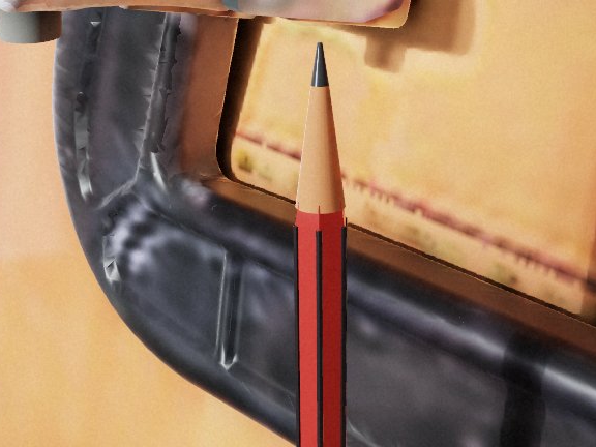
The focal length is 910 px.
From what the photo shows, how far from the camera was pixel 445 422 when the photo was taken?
161 mm

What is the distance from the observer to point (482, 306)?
155mm

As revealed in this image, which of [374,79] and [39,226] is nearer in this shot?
[374,79]

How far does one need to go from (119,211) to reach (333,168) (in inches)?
4.83

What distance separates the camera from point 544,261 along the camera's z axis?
0.162 metres

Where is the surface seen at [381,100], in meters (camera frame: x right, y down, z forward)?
(0.017, -0.025, 0.184)

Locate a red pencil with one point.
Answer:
(324, 338)

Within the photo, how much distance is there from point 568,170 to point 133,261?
0.356ft

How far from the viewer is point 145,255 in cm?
21.7

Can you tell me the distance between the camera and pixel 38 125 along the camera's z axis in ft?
0.901

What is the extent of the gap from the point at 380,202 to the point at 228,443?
0.080 metres

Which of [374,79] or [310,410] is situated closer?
[310,410]

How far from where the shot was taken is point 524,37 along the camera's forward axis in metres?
0.160

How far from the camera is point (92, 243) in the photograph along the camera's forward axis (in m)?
0.228

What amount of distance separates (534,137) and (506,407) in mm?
47

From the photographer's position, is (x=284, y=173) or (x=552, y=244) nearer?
(x=552, y=244)

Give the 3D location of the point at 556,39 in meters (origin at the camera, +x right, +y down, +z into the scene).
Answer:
(0.044, -0.031, 0.156)

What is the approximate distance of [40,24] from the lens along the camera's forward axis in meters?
0.133
